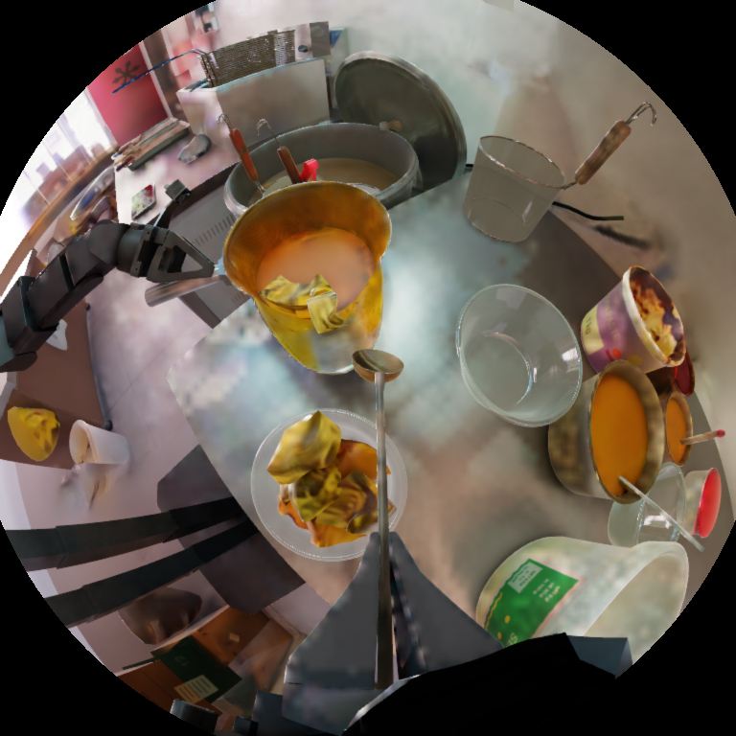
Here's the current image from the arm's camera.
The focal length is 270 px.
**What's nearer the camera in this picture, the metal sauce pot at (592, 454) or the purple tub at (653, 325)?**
the metal sauce pot

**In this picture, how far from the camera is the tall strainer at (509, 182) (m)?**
0.293 m

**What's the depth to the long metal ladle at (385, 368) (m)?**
0.199 m

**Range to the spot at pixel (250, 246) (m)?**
0.346 m

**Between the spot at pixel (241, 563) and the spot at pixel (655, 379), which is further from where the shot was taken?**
the spot at pixel (241, 563)

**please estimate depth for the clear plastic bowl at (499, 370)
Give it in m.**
0.334 m

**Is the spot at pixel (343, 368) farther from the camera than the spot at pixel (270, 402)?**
no

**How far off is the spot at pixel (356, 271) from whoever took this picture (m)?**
0.368 m

